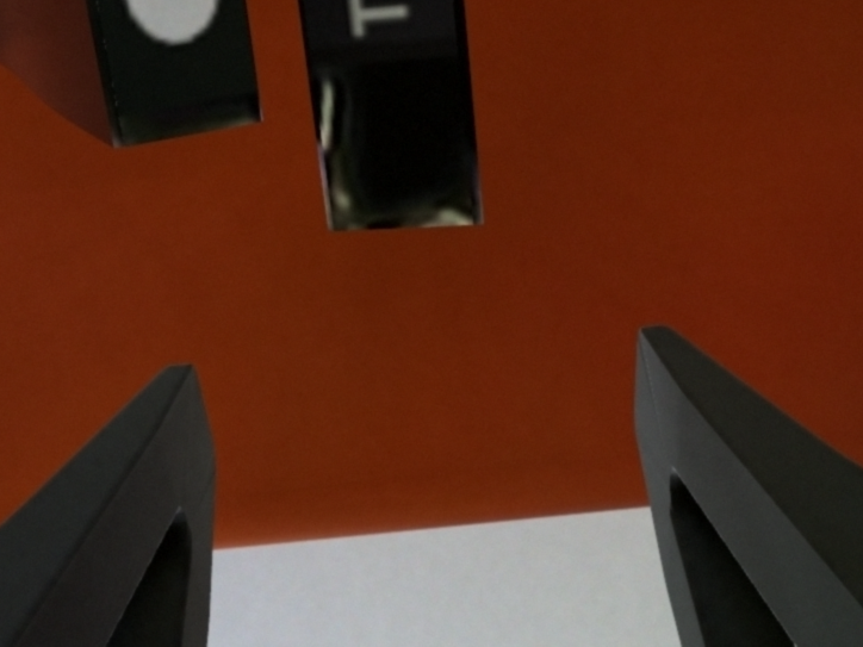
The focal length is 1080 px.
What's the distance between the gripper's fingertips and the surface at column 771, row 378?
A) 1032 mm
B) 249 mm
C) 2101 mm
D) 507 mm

B) 249 mm

